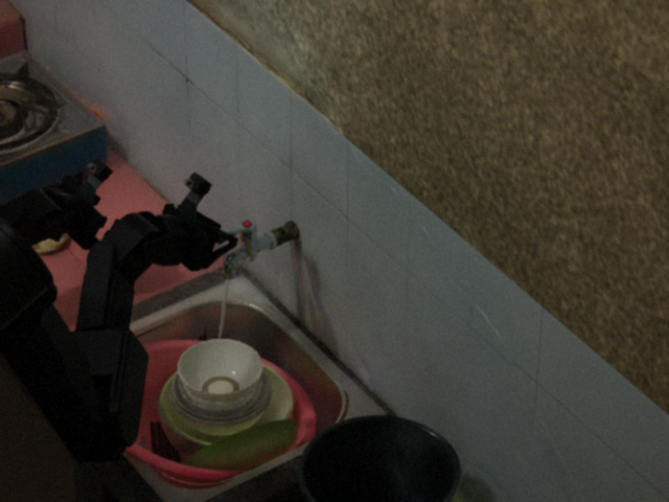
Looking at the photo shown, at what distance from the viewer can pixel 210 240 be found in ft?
11.92

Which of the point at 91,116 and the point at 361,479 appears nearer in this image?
the point at 361,479

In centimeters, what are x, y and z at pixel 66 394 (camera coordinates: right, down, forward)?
(-36.7, 19.7, 331.8)

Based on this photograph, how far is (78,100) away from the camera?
13.885 ft

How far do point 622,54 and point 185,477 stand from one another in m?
1.12

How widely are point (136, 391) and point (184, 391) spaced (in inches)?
13.91

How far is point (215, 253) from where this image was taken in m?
3.69

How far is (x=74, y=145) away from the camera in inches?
163.89

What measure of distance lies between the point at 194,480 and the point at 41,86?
918 mm

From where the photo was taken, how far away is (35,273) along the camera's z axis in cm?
314.7

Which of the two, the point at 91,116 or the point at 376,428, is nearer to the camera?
the point at 376,428

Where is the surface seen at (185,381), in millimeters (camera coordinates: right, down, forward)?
(-234, 204, 3809)

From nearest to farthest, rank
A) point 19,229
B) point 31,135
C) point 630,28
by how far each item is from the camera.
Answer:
point 630,28 → point 19,229 → point 31,135

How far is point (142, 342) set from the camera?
3.89m

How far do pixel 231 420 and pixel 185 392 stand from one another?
104 millimetres

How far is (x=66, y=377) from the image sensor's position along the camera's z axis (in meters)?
3.29

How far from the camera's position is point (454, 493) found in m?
3.43

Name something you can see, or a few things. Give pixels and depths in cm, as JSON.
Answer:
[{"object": "white bowl", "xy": [222, 364], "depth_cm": 386.0}, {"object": "large bowl", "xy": [181, 442], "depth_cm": 378.7}, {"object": "silver tap", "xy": [234, 257], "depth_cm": 374.6}]
